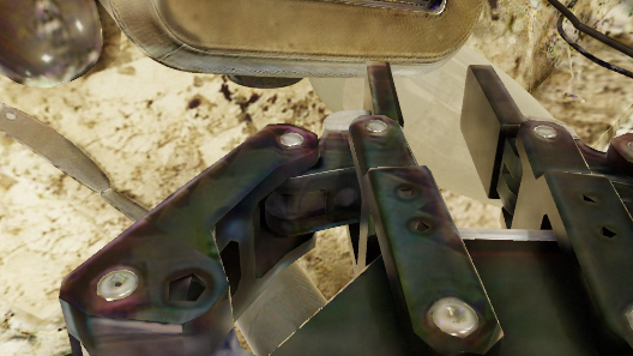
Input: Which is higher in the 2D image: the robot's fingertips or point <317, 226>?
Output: the robot's fingertips
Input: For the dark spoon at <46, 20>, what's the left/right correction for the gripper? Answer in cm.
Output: left: 20.7 centimetres
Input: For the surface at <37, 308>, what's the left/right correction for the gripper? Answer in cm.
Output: left: 25.3 centimetres
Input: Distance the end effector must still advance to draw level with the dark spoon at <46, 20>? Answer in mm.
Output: 190 millimetres
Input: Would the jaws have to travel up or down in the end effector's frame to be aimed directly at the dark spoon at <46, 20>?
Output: down
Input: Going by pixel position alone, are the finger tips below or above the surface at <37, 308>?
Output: above
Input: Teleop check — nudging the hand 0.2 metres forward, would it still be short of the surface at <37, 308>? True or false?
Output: false
